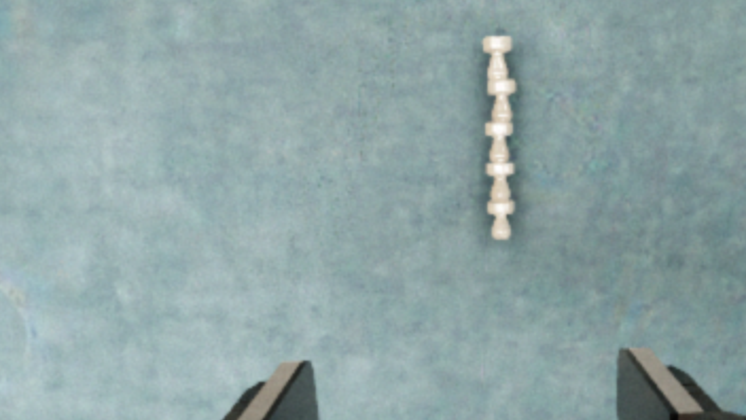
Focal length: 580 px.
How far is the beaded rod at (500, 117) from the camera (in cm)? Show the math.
Actual span ≈ 8.2 cm
Endpoints: (498, 36), (503, 239)
Apparent span = √((503 - 498)² + (239 - 36)²) = 203 px
Depth = focal length × actual span / apparent span = 580 × 8.2 / 203 = 23.4 cm
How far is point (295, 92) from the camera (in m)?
0.249
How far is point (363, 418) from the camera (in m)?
0.290
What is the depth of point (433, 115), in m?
0.250
